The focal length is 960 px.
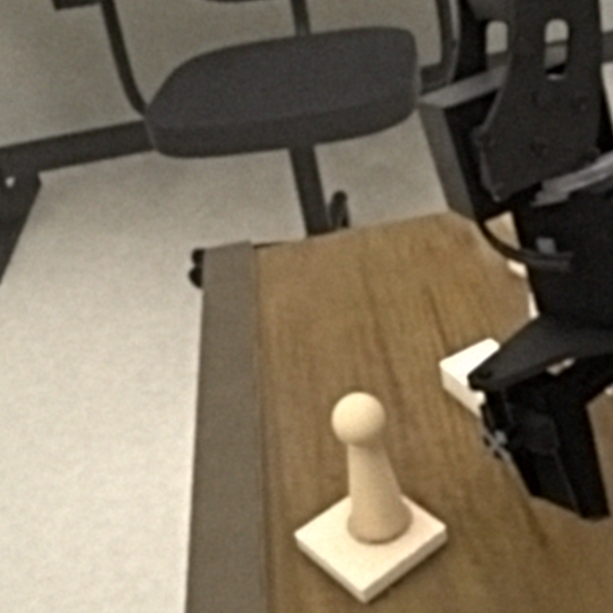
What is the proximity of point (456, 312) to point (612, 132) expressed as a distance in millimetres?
272

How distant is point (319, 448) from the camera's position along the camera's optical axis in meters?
0.451

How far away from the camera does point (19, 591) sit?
4.726ft

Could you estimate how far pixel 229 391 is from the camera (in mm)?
492

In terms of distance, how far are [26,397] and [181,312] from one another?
14.16 inches

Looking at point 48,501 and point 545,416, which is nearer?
point 545,416

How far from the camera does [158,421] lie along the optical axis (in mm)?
1733

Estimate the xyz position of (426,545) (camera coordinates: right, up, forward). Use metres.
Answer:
(0.047, -0.095, 0.375)

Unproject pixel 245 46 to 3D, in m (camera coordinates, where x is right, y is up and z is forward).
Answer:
(-0.120, 0.515, 1.922)

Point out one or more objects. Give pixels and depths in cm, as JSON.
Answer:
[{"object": "wooden pawn", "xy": [367, 469], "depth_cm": 36.4}, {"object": "square white plate", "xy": [358, 566], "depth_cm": 37.0}]

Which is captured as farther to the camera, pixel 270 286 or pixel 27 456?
pixel 27 456

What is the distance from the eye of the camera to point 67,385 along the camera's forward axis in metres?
1.894

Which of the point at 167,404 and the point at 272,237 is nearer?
the point at 167,404

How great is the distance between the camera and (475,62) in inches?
11.06

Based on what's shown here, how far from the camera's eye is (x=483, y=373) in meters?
0.270

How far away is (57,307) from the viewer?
2174 mm

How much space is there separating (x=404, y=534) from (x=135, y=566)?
3.718 ft

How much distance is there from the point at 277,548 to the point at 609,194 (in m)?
0.222
